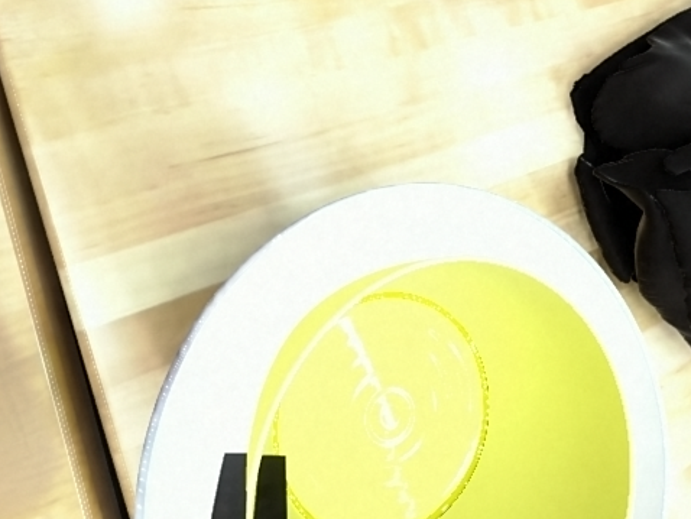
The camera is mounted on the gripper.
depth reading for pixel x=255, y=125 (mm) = 192
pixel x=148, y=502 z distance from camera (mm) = 122
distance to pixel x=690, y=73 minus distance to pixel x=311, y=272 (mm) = 61
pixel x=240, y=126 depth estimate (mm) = 189
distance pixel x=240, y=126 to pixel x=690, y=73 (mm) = 222
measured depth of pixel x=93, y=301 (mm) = 174
